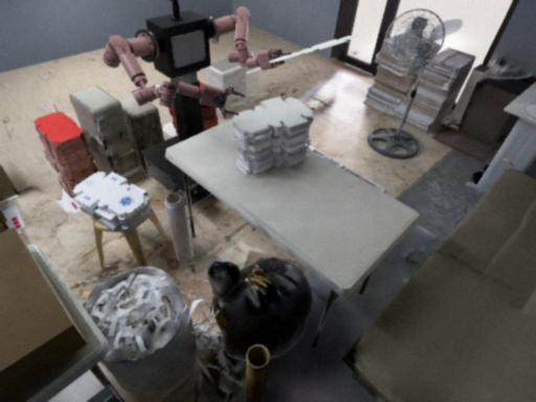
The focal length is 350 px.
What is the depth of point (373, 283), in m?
2.24
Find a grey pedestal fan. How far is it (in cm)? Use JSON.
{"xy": [423, 47], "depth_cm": 270.6}
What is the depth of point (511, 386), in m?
1.38
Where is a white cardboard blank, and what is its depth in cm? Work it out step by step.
Location: (255, 121)
Endpoints: (232, 117), (308, 108)
Size in the image = sqrt((308 - 232)^2 + (117 - 108)^2) = 77 px
True size ≈ 39.1 cm
Depth = focal length * true size / size in the image = 350 * 39.1 / 77 = 177.7 cm
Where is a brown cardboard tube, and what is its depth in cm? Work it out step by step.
Location: (254, 359)
Endpoints: (246, 373), (267, 373)
Size in the image = 267 - 246 = 21 px
True size ≈ 8.7 cm
Depth = focal length * true size / size in the image = 350 * 8.7 / 21 = 145.0 cm
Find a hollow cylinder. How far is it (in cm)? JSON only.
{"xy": [184, 247], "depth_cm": 217.9}
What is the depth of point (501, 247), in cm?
195.0
